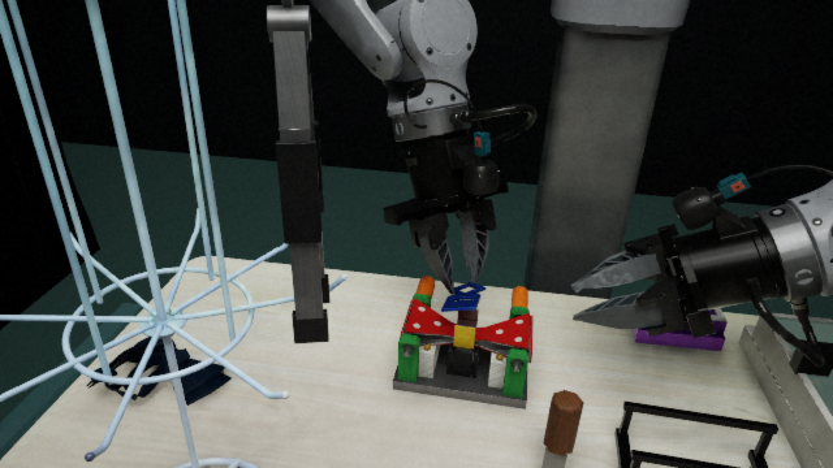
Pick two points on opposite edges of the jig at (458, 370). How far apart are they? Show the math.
True size ≈ 12.2 cm
Edge pixels: (398, 362), (526, 380)
Size in pixels = √((526 - 398)² + (380 - 362)²) = 129 px
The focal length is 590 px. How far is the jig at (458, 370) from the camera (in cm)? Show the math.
Depth = focal length · true size / size in pixels = 590 · 12.2 / 129 = 55.8 cm
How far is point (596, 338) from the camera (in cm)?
66.2
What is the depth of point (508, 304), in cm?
71.4
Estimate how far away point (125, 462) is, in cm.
50.0
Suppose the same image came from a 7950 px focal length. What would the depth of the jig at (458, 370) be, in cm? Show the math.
Depth = focal length · true size / size in pixels = 7950 · 12.2 / 129 = 751.9 cm
